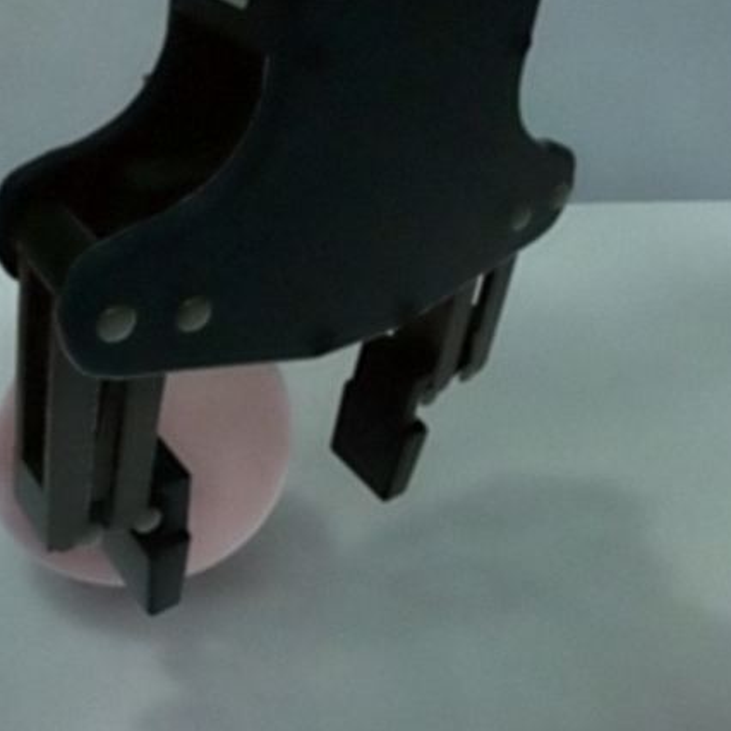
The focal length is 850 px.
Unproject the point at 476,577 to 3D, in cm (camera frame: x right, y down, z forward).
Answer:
(2.5, 4.6, 18.2)

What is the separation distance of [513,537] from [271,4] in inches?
5.68

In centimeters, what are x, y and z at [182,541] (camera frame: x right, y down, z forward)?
(-2.8, 2.8, 13.0)

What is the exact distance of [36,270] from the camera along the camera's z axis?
0.305 feet

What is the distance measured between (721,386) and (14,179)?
23.9 centimetres

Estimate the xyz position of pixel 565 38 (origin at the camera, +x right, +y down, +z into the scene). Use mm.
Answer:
(126, -195, 484)

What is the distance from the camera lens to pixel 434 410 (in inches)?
10.18

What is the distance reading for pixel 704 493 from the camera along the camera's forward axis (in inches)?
8.25

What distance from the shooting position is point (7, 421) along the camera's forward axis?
15.8 cm

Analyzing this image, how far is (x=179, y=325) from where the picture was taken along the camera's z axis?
0.310ft

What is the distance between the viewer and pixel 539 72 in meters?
0.490

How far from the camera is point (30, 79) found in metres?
0.454

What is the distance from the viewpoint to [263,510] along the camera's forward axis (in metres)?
0.167

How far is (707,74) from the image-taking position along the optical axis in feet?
1.647
